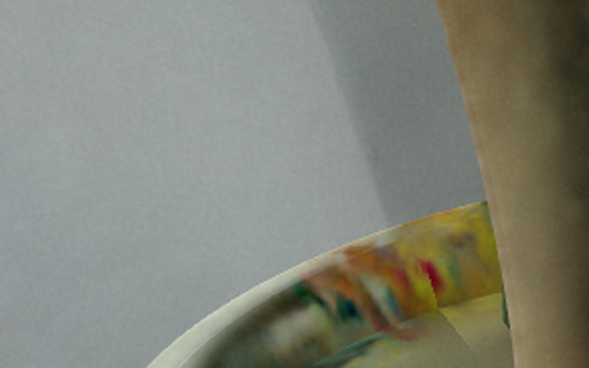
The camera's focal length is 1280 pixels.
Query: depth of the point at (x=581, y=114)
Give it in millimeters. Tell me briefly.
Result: It's 65 millimetres away.
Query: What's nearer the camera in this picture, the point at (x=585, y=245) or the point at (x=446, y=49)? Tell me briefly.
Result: The point at (x=585, y=245) is closer to the camera.
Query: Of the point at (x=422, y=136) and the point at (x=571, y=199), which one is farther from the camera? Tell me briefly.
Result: Farther: the point at (x=422, y=136)
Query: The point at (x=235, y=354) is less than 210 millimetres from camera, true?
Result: Yes
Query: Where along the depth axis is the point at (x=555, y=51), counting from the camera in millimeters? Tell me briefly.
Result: It's about 64 millimetres away.
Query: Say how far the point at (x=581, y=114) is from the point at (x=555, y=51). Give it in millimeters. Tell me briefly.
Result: That's roughly 4 millimetres.
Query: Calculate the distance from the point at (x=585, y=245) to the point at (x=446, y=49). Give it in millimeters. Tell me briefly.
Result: They're about 674 millimetres apart.
